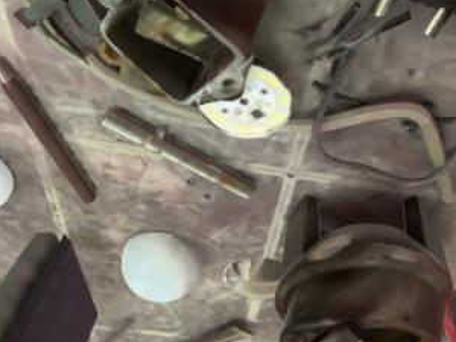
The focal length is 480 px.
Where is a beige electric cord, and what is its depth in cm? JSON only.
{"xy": [361, 111], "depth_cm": 23.0}
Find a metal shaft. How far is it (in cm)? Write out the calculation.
Pixel: (174, 155)
Edges: (105, 113), (255, 191)
Apparent size = sqrt((255 - 105)^2 + (191 - 113)^2) = 169 px
Real size: about 9.1 cm
Distance = focal length * real size / apparent size = 480 * 9.1 / 169 = 25.8 cm
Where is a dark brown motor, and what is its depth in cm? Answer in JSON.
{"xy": [361, 288], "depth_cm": 23.7}
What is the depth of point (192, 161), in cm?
26.1
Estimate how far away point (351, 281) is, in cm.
23.9
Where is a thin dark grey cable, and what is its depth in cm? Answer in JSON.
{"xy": [348, 61], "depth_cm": 21.0}
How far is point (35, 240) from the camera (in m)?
0.081
